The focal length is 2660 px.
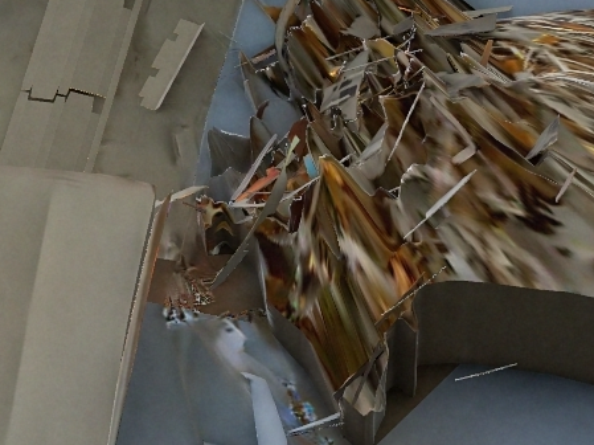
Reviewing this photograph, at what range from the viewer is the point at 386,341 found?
7.582 feet

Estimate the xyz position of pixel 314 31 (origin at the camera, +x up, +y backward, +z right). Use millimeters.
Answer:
(183, -2555, 16)

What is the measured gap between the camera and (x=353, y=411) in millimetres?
2304

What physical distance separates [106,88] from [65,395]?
1.439 feet

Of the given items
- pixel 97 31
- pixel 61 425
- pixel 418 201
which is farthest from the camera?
pixel 97 31

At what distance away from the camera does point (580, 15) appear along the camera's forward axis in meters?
2.596

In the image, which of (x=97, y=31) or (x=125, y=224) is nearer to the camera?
(x=125, y=224)

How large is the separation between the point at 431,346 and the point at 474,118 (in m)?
0.206

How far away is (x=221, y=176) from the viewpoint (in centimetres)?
248.4

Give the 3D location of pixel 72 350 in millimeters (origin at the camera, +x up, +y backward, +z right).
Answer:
(-107, -2227, -188)

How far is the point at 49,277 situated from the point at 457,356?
38.3cm

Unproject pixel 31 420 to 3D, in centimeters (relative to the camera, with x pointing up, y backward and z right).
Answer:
(-16.3, -219.0, -21.9)

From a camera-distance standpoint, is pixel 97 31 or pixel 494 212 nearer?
pixel 494 212

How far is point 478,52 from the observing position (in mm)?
2503

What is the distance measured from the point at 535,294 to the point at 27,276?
0.436 meters

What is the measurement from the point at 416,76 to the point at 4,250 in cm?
40.9

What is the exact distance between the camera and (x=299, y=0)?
2550 millimetres

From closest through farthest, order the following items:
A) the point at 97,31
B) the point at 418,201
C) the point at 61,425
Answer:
the point at 61,425
the point at 418,201
the point at 97,31

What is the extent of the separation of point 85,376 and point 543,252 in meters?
0.411

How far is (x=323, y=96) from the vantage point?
2.485m

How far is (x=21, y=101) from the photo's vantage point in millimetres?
2535

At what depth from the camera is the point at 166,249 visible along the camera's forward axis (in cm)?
245.6
